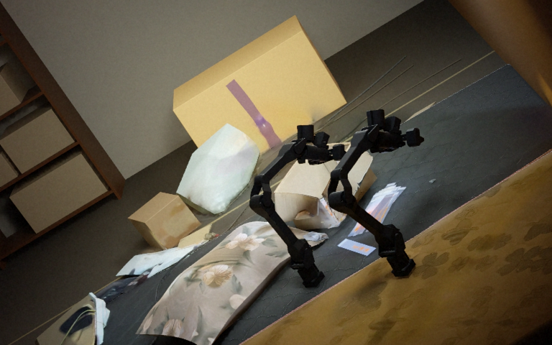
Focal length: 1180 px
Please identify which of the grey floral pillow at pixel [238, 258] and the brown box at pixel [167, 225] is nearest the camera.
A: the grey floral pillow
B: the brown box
A: the grey floral pillow
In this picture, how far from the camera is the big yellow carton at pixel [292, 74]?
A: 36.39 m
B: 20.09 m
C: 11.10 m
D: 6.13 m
D: 6.13 m
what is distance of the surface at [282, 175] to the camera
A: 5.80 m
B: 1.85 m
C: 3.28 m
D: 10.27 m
A: 5.80 m
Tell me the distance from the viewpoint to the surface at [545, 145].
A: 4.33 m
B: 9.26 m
A: 4.33 m
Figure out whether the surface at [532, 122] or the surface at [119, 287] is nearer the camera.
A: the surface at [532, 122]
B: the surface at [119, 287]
A: the surface at [532, 122]
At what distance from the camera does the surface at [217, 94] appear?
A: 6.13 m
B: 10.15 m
A: 6.13 m
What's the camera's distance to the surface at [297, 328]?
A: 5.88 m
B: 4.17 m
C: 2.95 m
B: 4.17 m
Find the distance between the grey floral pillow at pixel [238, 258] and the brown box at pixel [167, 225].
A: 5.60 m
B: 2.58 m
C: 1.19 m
C: 1.19 m
